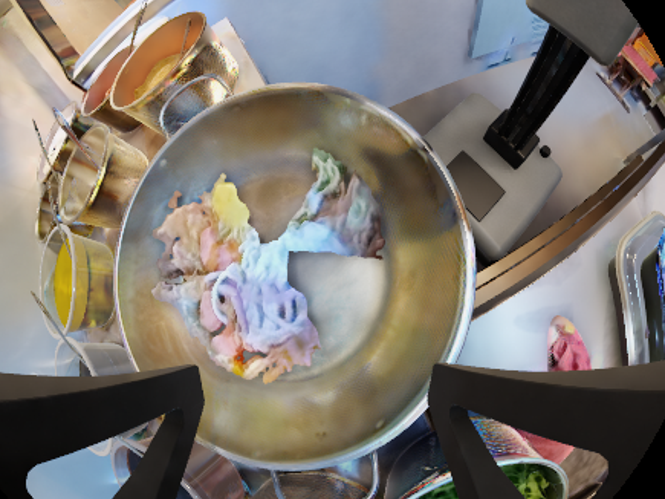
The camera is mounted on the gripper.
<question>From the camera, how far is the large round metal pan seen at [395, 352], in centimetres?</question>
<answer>21.0 centimetres.</answer>
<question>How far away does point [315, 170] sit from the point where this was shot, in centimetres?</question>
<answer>27.4 centimetres.</answer>
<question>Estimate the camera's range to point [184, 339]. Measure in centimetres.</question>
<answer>26.1 centimetres.</answer>
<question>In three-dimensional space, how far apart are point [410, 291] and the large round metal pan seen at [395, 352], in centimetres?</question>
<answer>5.2 centimetres.</answer>
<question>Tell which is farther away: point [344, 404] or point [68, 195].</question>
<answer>Point [68, 195].</answer>
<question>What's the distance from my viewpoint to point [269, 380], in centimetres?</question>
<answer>25.1 centimetres.</answer>
